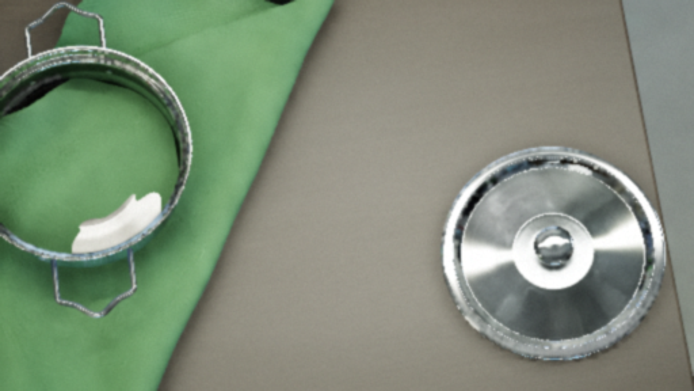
The range from the camera to the steel pot lid at 557,291 is 118.4 cm.
The depth of the spot at pixel 407,124 is 121.6 cm.
The photo places the spot at pixel 302,238 at a depth of 119.9 cm.
The distance from the camera to the spot at pixel 140,44 is 122.6 cm.
In camera coordinates, the spot at pixel 274,67 has a depth of 121.1 cm.
